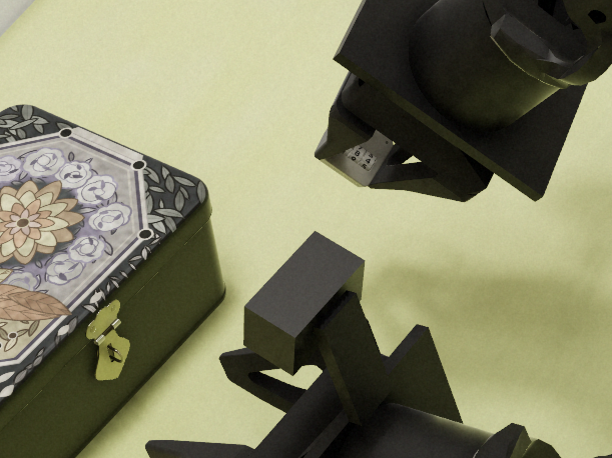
Which is at less depth: the spot at pixel (607, 391) or the spot at pixel (241, 94)?
the spot at pixel (607, 391)
Which is at less depth: the spot at pixel (307, 223) or the spot at pixel (68, 321)?
the spot at pixel (68, 321)
How far does the camera sit from the spot at pixel (188, 76)?
99.7 cm
Tell me how far into the scene the spot at pixel (227, 70) sits, measured from the camera.
99.7 cm
I'd like the distance from the camera to the spot at pixel (9, 141).
87.1 cm
Please give distance of the spot at pixel (241, 94) from the spot at pixel (607, 391).
27.8 cm
